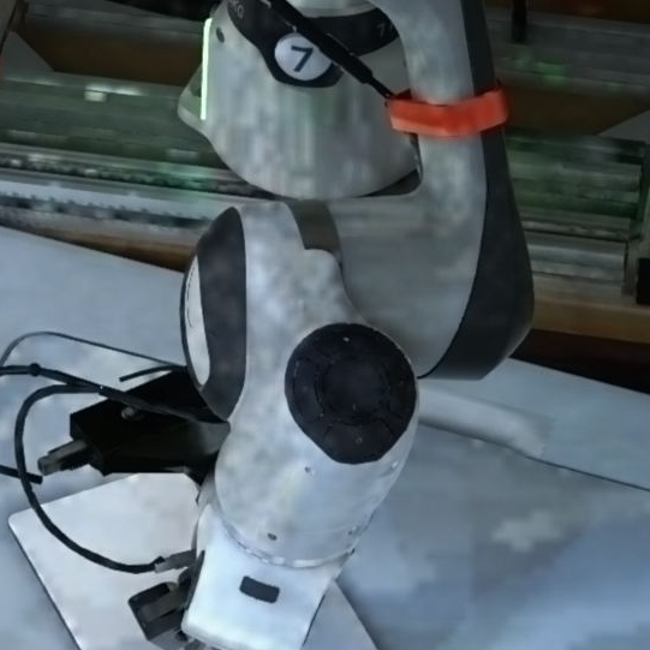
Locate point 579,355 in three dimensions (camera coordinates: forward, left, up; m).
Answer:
(2.812, -0.165, -0.019)

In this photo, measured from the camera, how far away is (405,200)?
2282mm

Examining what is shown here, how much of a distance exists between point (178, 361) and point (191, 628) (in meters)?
0.453

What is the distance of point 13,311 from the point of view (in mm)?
2743

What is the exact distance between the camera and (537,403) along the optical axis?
2689 millimetres

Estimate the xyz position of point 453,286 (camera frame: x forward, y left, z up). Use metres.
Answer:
(2.257, -0.067, 0.020)

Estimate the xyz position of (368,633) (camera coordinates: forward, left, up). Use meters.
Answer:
(2.522, -0.025, -0.180)

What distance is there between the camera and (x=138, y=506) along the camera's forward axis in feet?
8.511

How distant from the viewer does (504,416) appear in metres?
2.682

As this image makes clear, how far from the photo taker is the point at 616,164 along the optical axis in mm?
2811

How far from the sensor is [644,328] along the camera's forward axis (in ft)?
9.097

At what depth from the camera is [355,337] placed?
2.188 m

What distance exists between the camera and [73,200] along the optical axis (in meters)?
2.795
